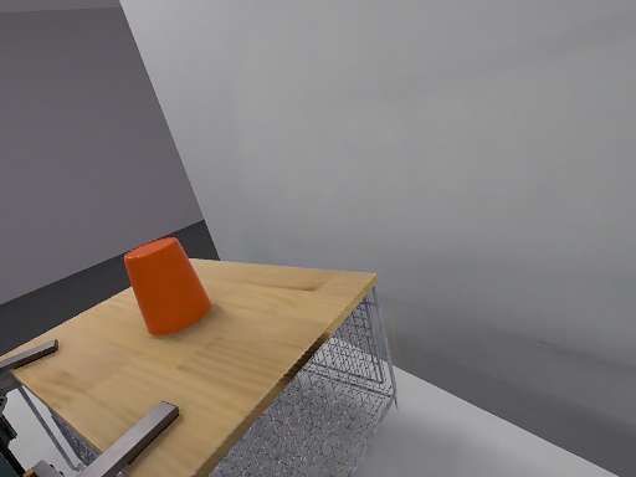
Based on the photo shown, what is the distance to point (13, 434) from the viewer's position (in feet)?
1.291

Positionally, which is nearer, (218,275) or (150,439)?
(150,439)

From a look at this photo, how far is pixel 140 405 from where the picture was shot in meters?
0.271

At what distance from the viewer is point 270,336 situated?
1.042ft

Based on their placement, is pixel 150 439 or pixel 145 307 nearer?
pixel 150 439

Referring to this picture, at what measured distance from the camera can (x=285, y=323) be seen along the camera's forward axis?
1.085 feet

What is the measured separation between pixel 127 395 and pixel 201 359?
6.1 centimetres

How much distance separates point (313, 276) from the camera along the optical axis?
16.16 inches

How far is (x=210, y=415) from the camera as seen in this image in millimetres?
244

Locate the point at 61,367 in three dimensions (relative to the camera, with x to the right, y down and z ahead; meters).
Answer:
(-0.257, 0.129, 0.355)

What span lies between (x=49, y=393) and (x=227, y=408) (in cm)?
19.2

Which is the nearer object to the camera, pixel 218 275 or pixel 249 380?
pixel 249 380

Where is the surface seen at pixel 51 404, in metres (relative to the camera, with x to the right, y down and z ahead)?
(-0.226, 0.141, 0.300)

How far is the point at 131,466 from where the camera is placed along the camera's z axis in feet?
0.722

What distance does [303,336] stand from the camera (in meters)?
0.305

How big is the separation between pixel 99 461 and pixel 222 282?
0.254 meters

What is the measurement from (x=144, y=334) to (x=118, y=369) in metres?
0.054
